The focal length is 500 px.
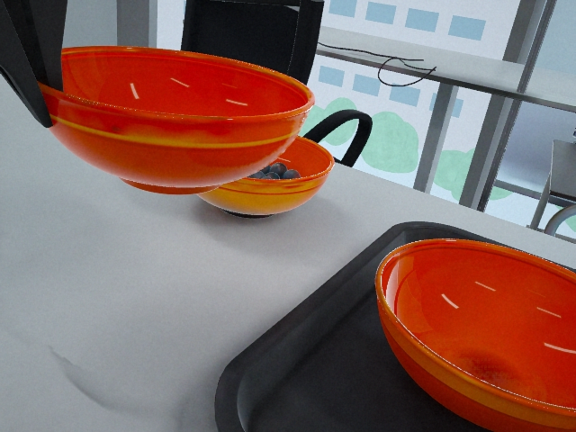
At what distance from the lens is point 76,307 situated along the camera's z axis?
1.066 ft

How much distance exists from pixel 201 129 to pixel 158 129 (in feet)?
0.058

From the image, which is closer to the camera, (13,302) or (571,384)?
(571,384)

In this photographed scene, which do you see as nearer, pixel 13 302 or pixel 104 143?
pixel 104 143

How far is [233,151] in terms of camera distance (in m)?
0.231

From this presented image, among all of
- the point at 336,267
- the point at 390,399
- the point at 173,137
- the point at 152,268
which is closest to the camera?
the point at 173,137

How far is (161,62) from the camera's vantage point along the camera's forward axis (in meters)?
0.338

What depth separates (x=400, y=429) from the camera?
265mm

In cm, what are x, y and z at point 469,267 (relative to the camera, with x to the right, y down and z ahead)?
(12.6, 3.6, 34.9)

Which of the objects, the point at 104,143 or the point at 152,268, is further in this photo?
the point at 152,268

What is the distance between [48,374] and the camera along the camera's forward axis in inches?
10.70

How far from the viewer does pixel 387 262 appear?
1.009 ft

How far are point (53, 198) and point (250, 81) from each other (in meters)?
0.235

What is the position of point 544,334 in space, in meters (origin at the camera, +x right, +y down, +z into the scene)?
(0.165, 0.076, 0.325)

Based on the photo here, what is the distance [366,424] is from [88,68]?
10.31 inches

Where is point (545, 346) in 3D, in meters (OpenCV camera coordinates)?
(0.163, 0.082, 0.319)

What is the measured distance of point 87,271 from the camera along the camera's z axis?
362 mm

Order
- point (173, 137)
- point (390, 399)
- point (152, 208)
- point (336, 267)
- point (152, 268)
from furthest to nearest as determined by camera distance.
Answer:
1. point (152, 208)
2. point (336, 267)
3. point (152, 268)
4. point (390, 399)
5. point (173, 137)

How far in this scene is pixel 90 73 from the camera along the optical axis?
31.0 centimetres

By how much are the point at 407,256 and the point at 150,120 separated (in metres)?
0.193

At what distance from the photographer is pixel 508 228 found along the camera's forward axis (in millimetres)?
531

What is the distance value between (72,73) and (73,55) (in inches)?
0.42

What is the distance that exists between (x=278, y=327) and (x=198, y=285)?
94 millimetres
